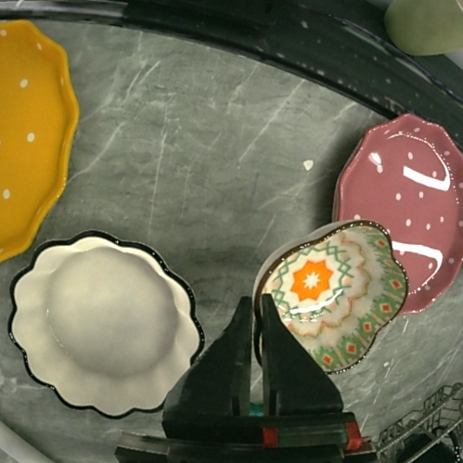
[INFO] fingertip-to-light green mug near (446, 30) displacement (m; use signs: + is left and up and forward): -0.160, 0.205, 0.086
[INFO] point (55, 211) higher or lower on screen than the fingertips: higher
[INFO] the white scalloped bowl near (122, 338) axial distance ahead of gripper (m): 0.037
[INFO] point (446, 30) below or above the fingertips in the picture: above
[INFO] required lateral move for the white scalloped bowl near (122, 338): left
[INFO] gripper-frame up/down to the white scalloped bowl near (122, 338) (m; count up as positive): -0.050
